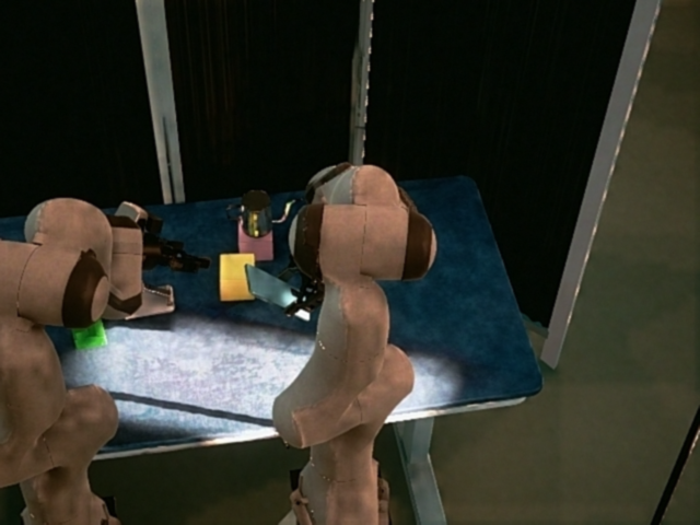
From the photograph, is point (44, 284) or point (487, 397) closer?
point (44, 284)

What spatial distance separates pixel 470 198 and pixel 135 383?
890 mm

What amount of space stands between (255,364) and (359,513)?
45.2cm

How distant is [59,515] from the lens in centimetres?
205.8

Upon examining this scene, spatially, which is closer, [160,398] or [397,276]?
[397,276]

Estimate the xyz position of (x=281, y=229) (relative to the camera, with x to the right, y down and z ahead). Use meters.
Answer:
(-0.154, -0.075, 2.731)

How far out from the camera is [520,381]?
2489 mm

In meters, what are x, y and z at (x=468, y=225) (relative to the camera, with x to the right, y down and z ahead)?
(0.269, -0.083, 2.757)

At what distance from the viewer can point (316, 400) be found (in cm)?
193.8

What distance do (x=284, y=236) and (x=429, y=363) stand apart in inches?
18.03

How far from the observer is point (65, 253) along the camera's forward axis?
174.4 centimetres

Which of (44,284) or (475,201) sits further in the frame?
(475,201)

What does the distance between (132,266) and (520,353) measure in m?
0.863

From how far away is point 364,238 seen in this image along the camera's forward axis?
69.92 inches

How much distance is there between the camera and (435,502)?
10.088 feet

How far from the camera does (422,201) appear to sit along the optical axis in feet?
9.185

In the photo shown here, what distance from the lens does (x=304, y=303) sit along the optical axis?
234.3 cm
